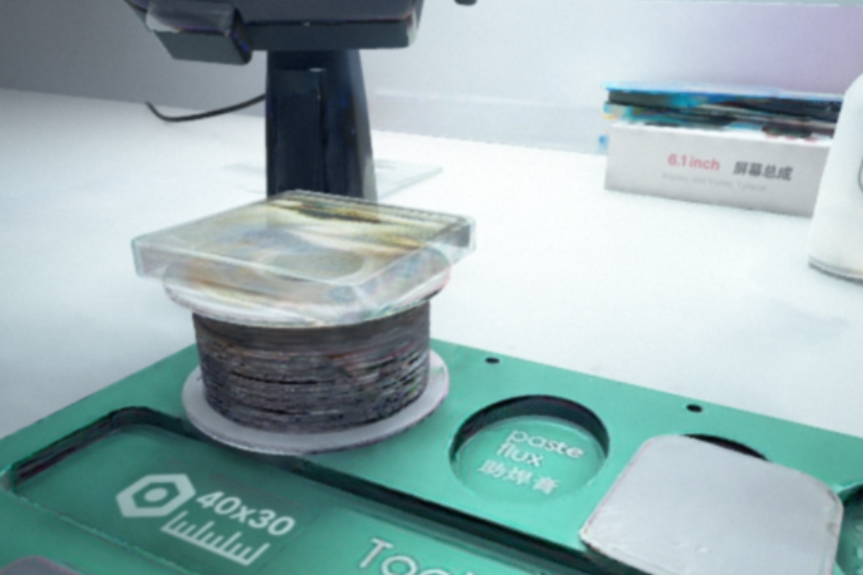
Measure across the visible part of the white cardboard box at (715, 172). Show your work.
Real size ≈ 4.2 cm
Edges: (711, 203), (721, 129)
Apparent size = sqrt((721 - 711)^2 + (203 - 129)^2) = 75 px
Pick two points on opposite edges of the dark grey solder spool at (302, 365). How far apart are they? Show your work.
Real size ≈ 5.4 cm
Edges: (190, 372), (439, 357)
Apparent size = sqrt((439 - 190)^2 + (372 - 357)^2) = 249 px
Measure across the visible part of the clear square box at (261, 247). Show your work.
Real size ≈ 5.4 cm
Edges: (153, 231), (436, 275)
Apparent size = sqrt((436 - 153)^2 + (275 - 231)^2) = 286 px
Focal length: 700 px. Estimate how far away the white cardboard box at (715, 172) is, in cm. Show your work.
Depth = focal length * real size / apparent size = 700 * 4.2 / 75 = 39.2 cm
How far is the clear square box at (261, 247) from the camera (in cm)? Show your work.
Depth = focal length * real size / apparent size = 700 * 5.4 / 286 = 13.2 cm
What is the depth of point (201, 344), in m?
0.132
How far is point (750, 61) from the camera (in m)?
0.481
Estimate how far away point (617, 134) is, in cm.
41.6
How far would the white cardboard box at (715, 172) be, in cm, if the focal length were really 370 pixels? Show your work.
Depth = focal length * real size / apparent size = 370 * 4.2 / 75 = 20.7 cm
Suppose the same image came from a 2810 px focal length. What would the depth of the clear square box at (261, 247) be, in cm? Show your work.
Depth = focal length * real size / apparent size = 2810 * 5.4 / 286 = 53.1 cm
